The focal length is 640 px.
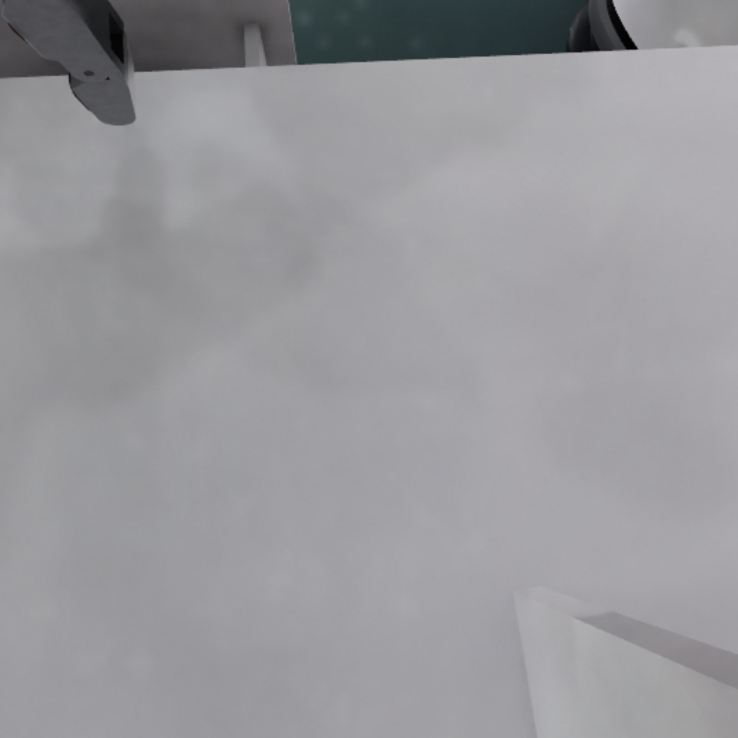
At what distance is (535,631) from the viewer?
1.104ft

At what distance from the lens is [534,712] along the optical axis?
363mm

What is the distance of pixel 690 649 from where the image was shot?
192 millimetres

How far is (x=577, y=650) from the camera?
10.68 inches

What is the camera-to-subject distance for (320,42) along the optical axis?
4.324 ft

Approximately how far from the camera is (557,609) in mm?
296
